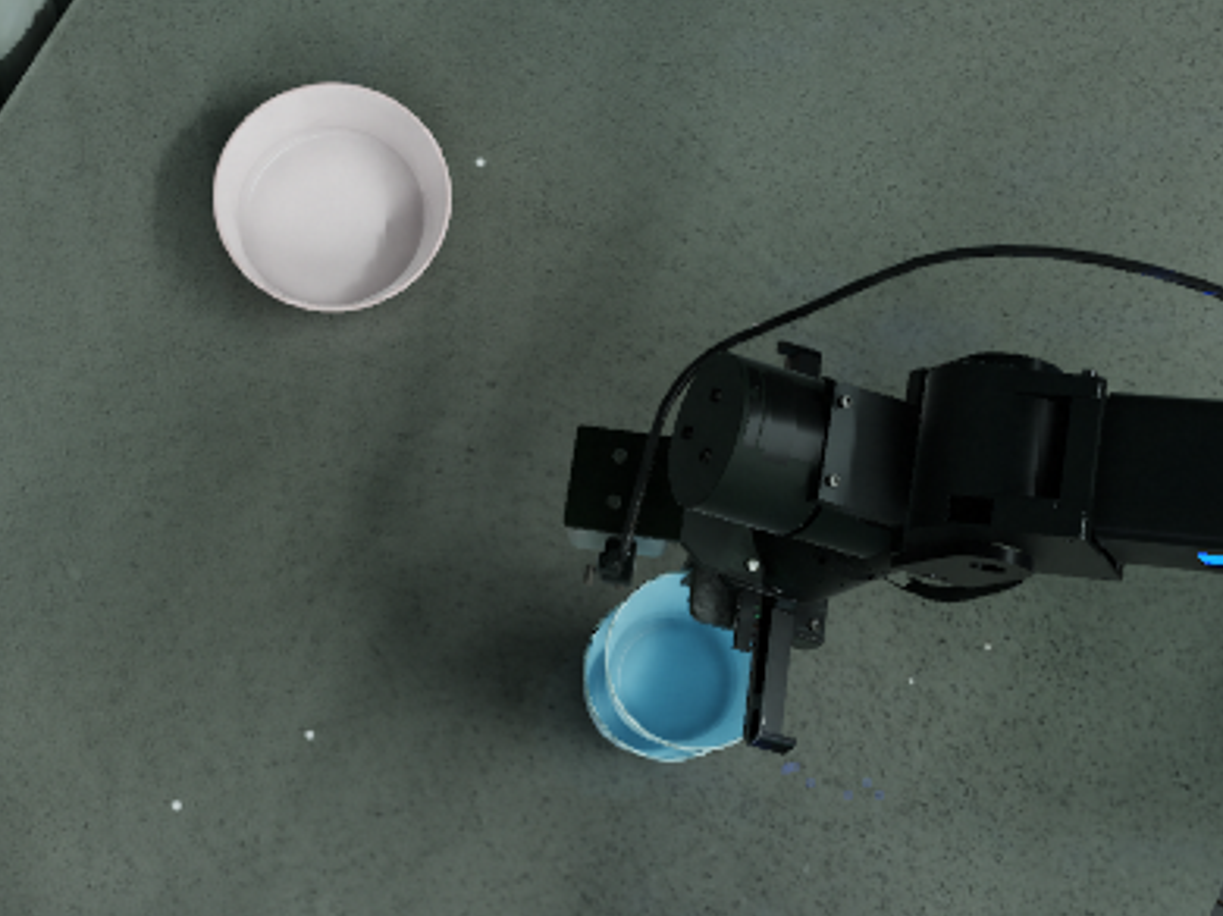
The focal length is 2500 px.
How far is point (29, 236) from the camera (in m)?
1.33
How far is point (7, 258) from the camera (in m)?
1.32
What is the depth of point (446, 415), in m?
1.30
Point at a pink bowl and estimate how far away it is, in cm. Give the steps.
Pixel: (324, 230)
Endpoints: (214, 196), (451, 196)
Size in pixels = 451 − 214 = 237 px
Physical size ≈ 12.3 cm
Distance from the camera = focal length × physical size ÷ size in pixels = 2500 × 12.3 ÷ 237 = 129.7 cm
